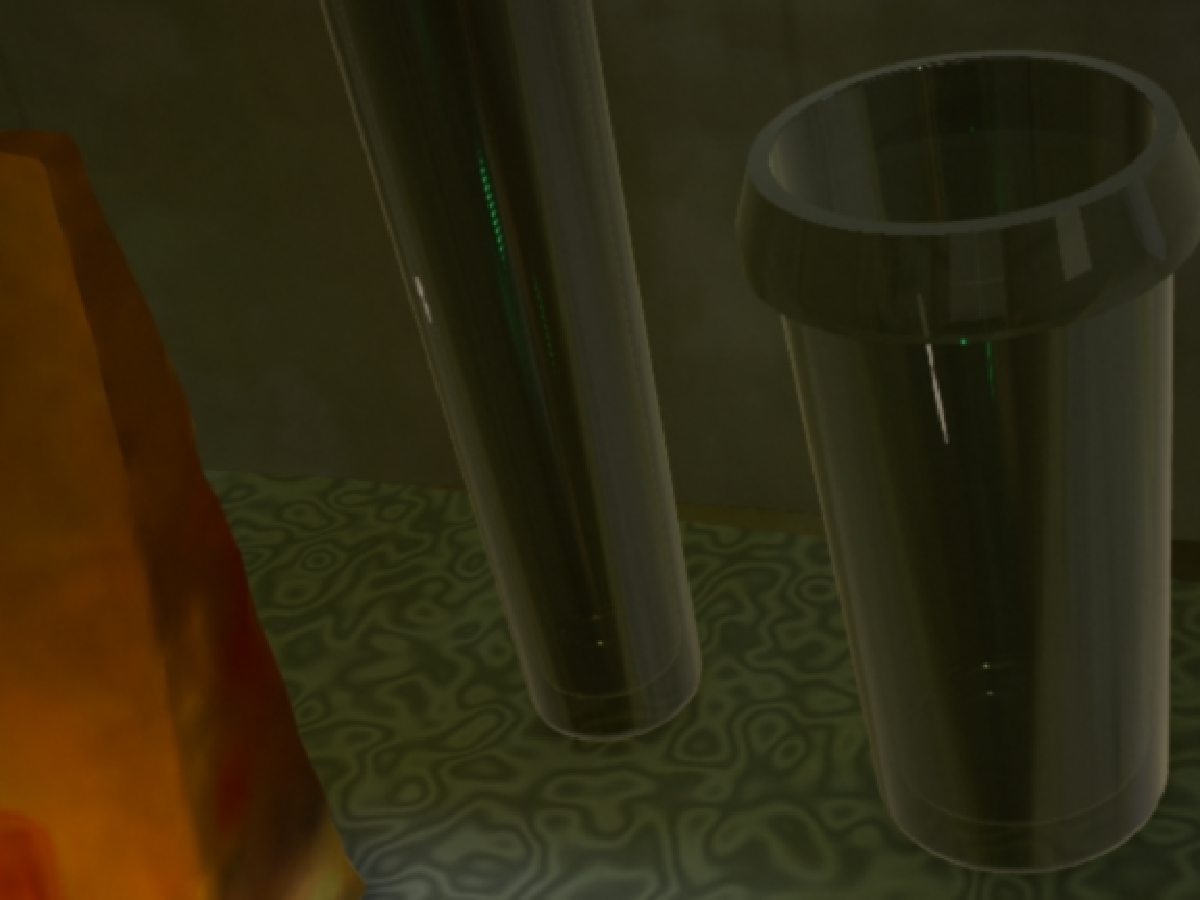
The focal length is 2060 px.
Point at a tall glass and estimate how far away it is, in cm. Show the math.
Position in the image: (528, 390)
Edges: (435, 381), (643, 319)
Span in pixels = sqrt((643 - 435)^2 + (381 - 319)^2) = 217 px
Physical span ≈ 4.2 cm
Depth = focal length * physical span / span in pixels = 2060 * 4.2 / 217 = 39.9 cm
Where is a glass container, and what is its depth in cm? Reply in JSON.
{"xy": [965, 292], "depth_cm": 31.0}
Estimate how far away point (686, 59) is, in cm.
44.6
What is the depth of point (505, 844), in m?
0.421
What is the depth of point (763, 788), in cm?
42.2
